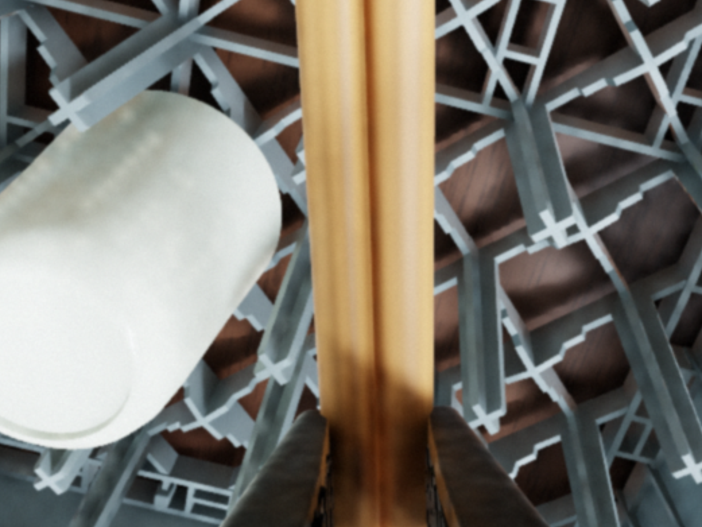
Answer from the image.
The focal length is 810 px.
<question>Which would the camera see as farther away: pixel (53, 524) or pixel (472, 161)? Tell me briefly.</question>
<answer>Of pixel (53, 524) and pixel (472, 161), the more distant from the viewpoint is pixel (53, 524).</answer>
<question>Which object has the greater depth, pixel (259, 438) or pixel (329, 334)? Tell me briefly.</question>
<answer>Between pixel (259, 438) and pixel (329, 334), the greater distance from the camera belongs to pixel (259, 438).</answer>
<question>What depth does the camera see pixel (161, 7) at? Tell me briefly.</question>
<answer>Pixel (161, 7) appears at a camera distance of 242 mm.</answer>
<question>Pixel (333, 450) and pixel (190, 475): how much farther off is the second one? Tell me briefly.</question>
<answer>Behind pixel (333, 450), at a greater camera distance, sits pixel (190, 475), by 240 mm.</answer>
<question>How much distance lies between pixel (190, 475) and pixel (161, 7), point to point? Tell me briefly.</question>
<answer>Pixel (161, 7) lies at a distance from pixel (190, 475) of about 184 mm.</answer>
